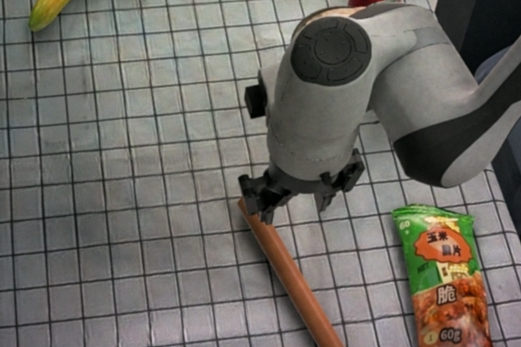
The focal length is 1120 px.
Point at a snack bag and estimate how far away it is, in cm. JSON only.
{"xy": [439, 322], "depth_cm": 131.4}
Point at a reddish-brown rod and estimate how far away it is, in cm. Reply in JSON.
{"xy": [303, 297], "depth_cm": 132.0}
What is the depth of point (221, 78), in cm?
153.0
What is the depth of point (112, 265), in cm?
135.5
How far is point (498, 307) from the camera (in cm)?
135.9
